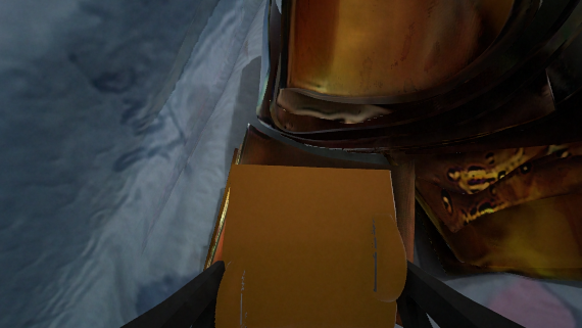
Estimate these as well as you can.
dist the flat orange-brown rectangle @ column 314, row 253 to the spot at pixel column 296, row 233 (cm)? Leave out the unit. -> 1.2
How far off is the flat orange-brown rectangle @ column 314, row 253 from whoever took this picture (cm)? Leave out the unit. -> 10.5
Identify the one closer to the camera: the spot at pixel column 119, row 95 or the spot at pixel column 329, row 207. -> spot at pixel column 329, row 207
